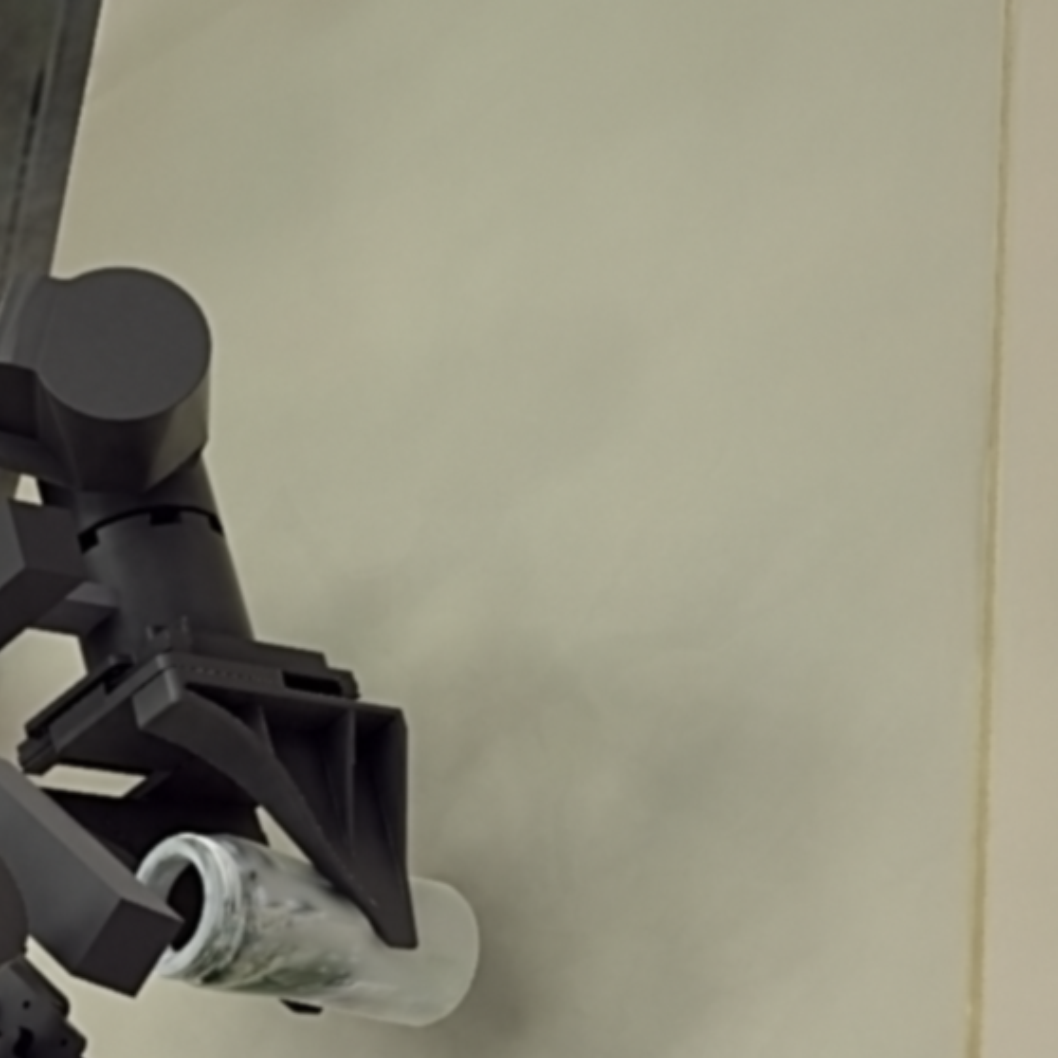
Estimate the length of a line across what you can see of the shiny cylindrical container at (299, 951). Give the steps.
True size: about 4.4 cm
Opposite edges: (290, 1000), (316, 870)
Apparent size = sqrt((316 - 290)^2 + (1000 - 870)^2) = 133 px
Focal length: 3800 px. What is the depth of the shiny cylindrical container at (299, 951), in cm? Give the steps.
Distance from the camera = focal length * true size / apparent size = 3800 * 4.4 / 133 = 125.7 cm
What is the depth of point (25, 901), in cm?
101.2
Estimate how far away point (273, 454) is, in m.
1.47
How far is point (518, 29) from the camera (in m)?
1.54
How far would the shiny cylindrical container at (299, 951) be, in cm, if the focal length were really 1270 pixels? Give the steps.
Distance from the camera = focal length * true size / apparent size = 1270 * 4.4 / 133 = 42.0 cm
